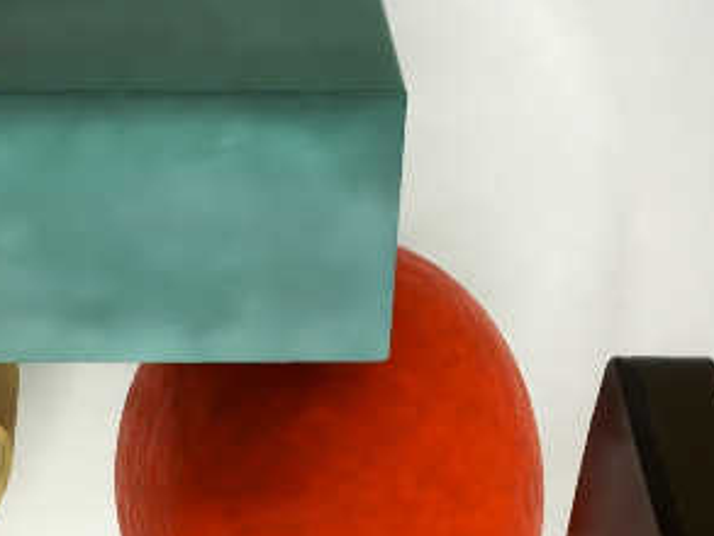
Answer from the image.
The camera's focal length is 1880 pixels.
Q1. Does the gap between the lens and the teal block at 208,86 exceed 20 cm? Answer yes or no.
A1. no

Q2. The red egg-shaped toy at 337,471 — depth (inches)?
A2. 6.1 in

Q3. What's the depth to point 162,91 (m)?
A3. 0.136 m

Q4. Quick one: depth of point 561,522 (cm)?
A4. 21.5 cm

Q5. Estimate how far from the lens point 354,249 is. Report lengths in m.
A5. 0.147 m

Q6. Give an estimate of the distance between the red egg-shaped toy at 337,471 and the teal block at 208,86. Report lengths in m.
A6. 0.037 m

